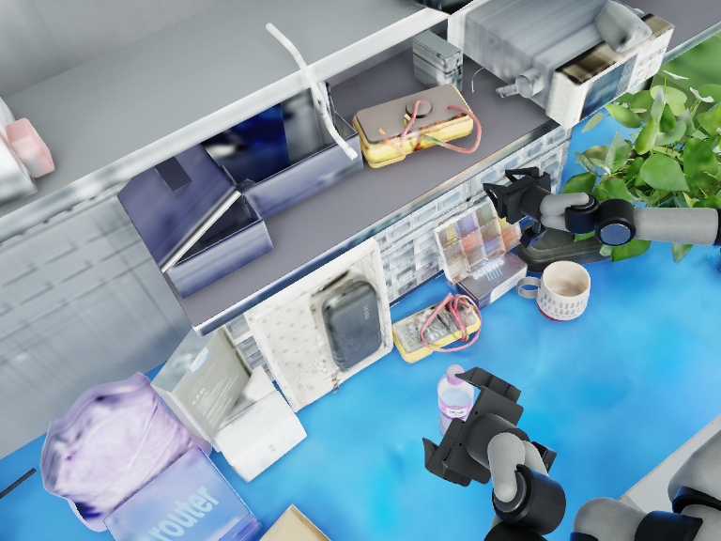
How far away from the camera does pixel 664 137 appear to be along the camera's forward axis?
1198 mm

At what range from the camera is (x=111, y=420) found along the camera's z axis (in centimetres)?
97.5

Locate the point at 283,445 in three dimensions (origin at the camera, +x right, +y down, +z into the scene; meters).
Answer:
(-0.143, 0.327, 1.133)

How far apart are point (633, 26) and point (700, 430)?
71.6 centimetres

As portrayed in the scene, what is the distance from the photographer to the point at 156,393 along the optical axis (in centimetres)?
102.2

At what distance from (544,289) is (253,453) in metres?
0.642

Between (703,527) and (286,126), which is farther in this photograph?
(286,126)

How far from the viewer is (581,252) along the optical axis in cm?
128.3

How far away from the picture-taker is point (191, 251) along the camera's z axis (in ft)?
2.911

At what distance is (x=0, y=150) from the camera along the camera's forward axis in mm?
625

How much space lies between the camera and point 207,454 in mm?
1162

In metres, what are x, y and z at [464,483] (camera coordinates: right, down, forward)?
(0.126, 0.259, 0.737)

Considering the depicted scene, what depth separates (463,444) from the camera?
2.277 ft

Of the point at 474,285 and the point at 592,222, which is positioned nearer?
the point at 592,222

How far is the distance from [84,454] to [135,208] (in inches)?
16.15

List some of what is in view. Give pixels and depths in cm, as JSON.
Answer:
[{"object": "black case", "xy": [354, 314], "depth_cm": 109.9}, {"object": "multimeter", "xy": [449, 121], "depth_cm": 92.2}, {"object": "grey upright cardboard box", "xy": [214, 373], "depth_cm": 104.2}, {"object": "clear parts box", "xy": [472, 241], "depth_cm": 125.4}, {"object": "small white box", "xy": [261, 450], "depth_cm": 109.0}]

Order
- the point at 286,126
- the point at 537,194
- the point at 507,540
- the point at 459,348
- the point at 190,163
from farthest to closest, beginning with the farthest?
the point at 459,348
the point at 537,194
the point at 286,126
the point at 190,163
the point at 507,540

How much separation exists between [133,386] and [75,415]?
0.320 feet
